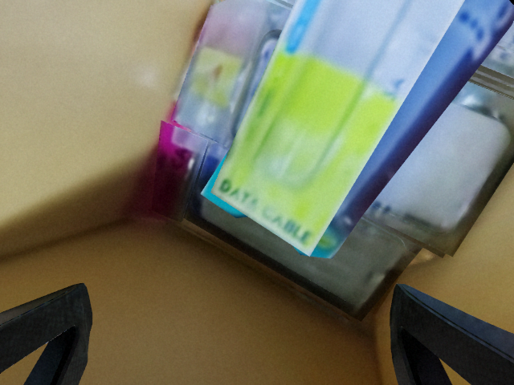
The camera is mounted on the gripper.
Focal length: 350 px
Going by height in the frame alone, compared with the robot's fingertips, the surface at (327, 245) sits higher.
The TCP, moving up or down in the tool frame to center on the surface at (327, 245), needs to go 5 cm down.
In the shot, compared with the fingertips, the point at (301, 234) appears higher.
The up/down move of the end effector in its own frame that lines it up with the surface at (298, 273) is 10 cm down.
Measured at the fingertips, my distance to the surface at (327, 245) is 14 cm.
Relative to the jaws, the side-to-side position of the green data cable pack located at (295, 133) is 3 cm right.
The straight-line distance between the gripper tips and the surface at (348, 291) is 20 cm.
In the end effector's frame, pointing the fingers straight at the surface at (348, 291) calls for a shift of 8 cm right and 11 cm down.
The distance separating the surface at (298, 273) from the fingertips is 20 cm.
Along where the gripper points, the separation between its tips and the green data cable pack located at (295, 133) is 13 cm.
